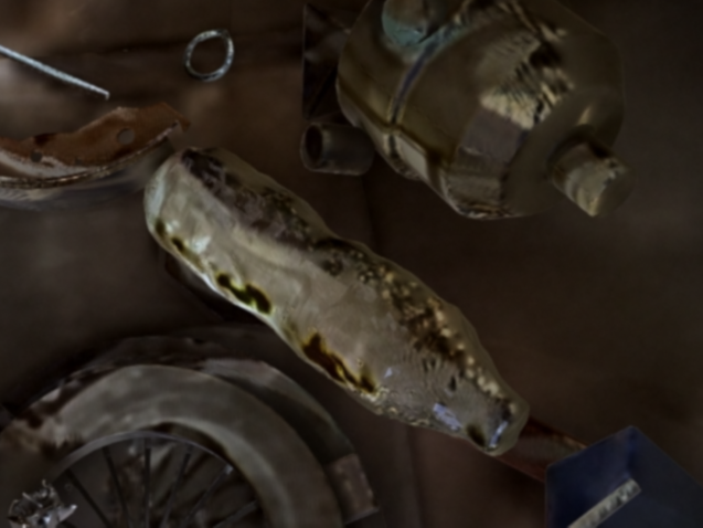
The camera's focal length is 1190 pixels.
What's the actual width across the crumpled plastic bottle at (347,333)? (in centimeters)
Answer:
5.7 centimeters
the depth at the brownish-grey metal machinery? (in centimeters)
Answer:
53.5 centimeters
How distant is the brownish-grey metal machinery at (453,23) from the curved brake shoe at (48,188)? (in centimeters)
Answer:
22.2 centimeters
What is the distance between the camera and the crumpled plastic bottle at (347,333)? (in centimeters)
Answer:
51.8 centimeters
